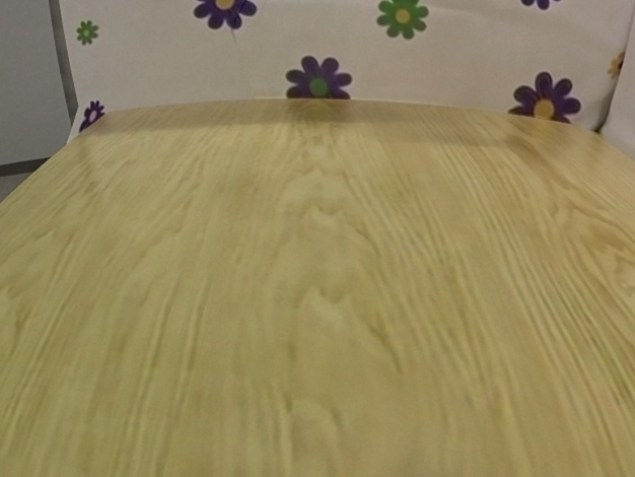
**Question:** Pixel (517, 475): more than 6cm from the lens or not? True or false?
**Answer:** True.

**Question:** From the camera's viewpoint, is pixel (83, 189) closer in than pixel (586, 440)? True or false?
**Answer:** False.

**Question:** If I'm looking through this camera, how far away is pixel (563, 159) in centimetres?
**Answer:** 35.2cm.

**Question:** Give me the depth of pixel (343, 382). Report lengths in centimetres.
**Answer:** 14.8cm.

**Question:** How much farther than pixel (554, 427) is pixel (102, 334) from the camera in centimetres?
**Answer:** 3.6cm.

